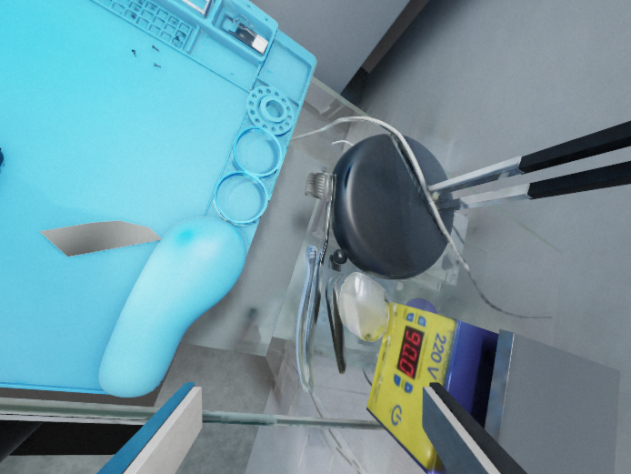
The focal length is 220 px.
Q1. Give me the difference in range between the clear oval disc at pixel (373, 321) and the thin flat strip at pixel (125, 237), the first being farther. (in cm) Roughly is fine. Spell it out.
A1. Six centimetres.

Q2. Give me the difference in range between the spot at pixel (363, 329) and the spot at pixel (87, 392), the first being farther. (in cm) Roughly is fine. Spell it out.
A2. Seven centimetres.

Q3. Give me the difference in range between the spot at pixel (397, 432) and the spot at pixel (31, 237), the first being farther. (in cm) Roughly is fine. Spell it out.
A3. Five centimetres.

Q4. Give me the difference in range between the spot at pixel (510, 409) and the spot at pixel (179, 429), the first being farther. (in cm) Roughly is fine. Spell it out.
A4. Six centimetres.

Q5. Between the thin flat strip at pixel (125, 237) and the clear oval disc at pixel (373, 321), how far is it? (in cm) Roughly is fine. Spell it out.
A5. Twenty centimetres.

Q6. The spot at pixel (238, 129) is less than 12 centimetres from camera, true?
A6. Nope.

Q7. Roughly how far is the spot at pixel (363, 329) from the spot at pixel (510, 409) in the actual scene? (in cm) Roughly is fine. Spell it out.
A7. Ten centimetres.

